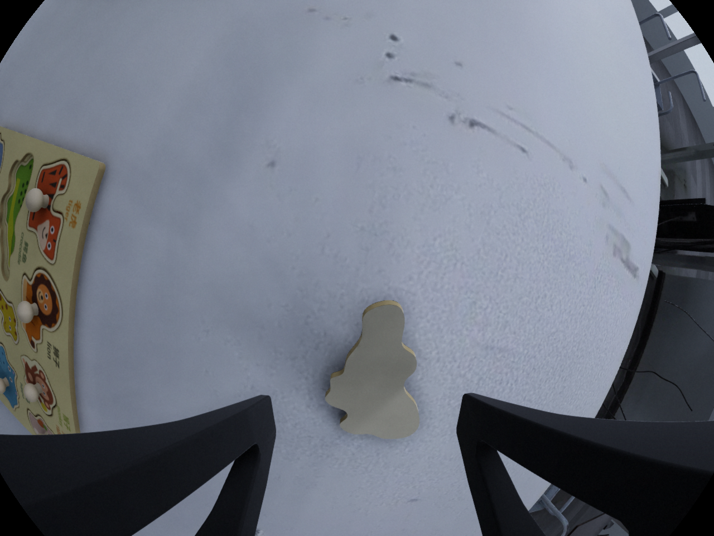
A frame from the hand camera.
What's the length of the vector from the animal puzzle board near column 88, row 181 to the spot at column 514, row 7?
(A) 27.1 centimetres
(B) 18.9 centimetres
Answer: (A) 27.1 centimetres
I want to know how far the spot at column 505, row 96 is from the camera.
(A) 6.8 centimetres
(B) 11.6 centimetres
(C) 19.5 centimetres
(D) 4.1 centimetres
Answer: (B) 11.6 centimetres
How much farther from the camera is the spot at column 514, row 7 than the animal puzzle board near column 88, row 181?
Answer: 2.4 centimetres
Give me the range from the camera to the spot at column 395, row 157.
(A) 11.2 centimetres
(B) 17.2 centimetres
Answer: (A) 11.2 centimetres
